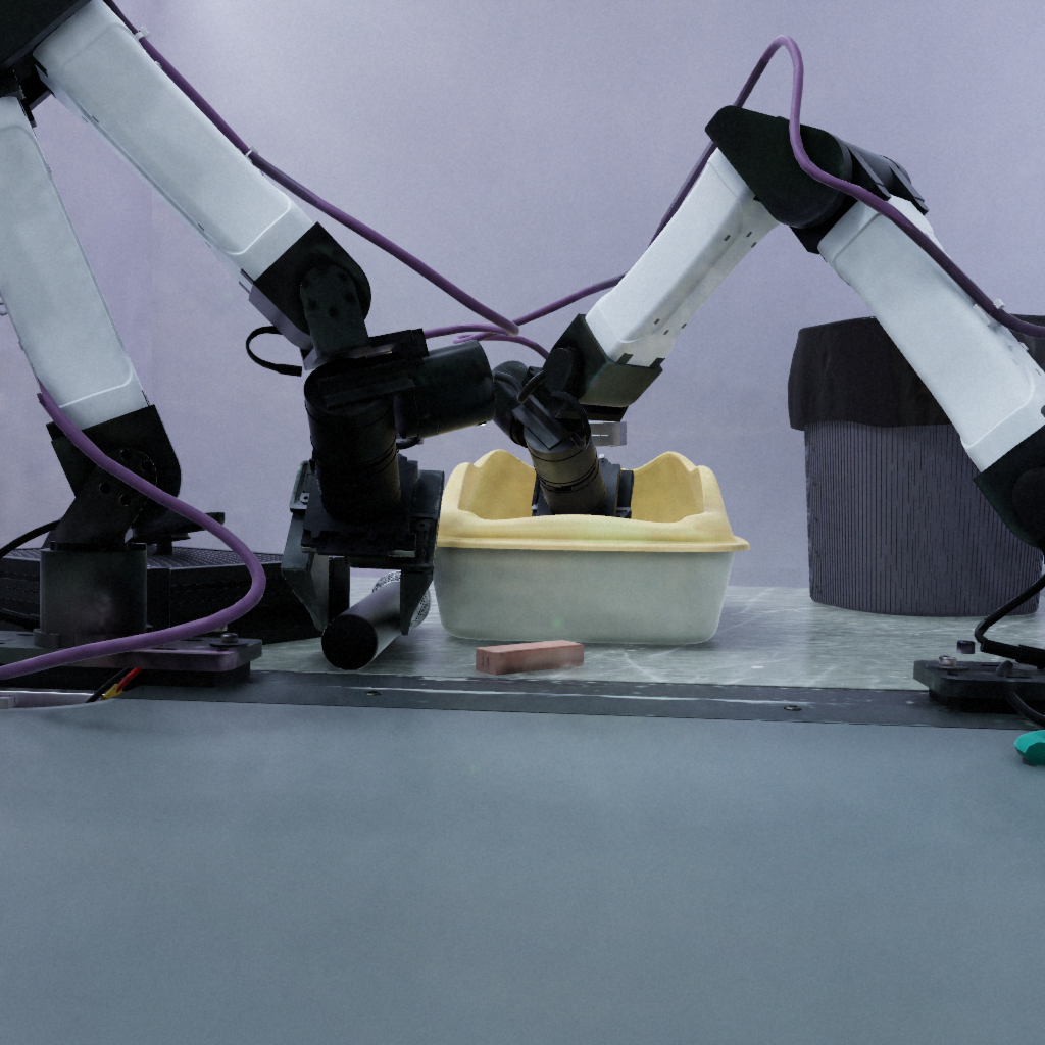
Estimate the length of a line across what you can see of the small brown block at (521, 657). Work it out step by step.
Real size ~ 7.9 cm
Edges: (475, 662), (583, 652)
Size in pixels = sqrt((583 - 475)**2 + (662 - 652)**2) = 108 px
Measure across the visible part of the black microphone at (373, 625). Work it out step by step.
Real size ~ 3.7 cm
Edges: (355, 604), (388, 643)
Size in pixels = sqrt((388 - 355)**2 + (643 - 604)**2) = 51 px
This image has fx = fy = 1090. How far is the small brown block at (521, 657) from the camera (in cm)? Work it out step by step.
Depth = focal length * real size / size in pixels = 1090 * 7.9 / 108 = 79.7 cm
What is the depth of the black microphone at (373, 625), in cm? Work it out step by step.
Depth = focal length * real size / size in pixels = 1090 * 3.7 / 51 = 79.1 cm
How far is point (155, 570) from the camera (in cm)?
76.2
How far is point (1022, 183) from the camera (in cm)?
139.6
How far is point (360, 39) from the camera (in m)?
1.444
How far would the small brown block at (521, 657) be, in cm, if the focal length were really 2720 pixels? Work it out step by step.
Depth = focal length * real size / size in pixels = 2720 * 7.9 / 108 = 199.0 cm
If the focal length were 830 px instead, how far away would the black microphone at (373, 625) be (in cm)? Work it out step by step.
Depth = focal length * real size / size in pixels = 830 * 3.7 / 51 = 60.2 cm
